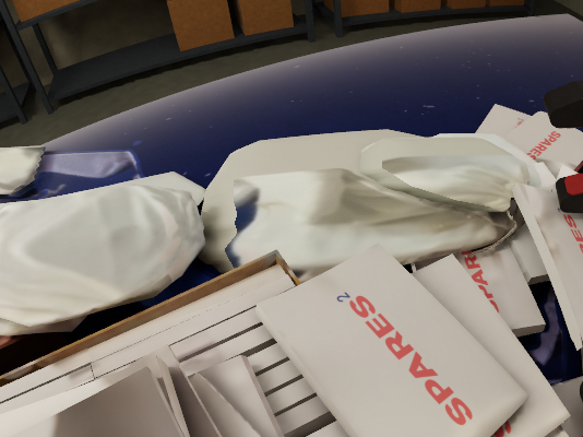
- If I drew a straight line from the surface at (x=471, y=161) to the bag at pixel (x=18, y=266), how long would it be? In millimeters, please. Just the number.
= 598
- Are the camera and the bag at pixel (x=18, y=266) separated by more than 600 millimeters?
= No
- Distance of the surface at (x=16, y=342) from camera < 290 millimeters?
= No
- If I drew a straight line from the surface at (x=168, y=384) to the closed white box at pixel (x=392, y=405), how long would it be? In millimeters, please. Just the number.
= 158
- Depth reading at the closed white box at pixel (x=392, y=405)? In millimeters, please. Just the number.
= 293
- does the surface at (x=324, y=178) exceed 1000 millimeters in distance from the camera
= No
